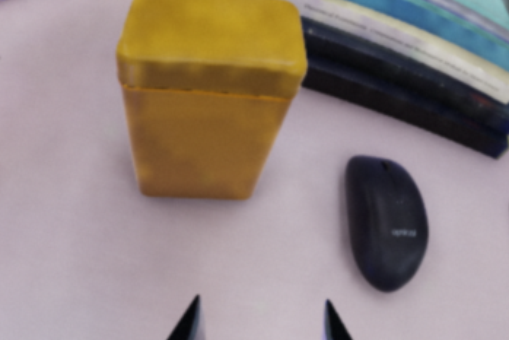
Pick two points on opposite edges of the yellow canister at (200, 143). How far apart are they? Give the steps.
Actual size ≈ 7.8 cm
Endpoints: (128, 138), (271, 148)
Apparent size = sqrt((271 - 128)^2 + (148 - 138)^2) = 143 px
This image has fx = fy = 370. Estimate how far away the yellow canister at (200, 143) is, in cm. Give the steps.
Depth = focal length * actual size / apparent size = 370 * 7.8 / 143 = 20.2 cm
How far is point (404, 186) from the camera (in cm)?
26.4
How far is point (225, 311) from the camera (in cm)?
22.9
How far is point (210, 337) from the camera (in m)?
0.221
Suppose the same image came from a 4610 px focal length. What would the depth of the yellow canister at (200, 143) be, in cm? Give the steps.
Depth = focal length * actual size / apparent size = 4610 * 7.8 / 143 = 251.5 cm
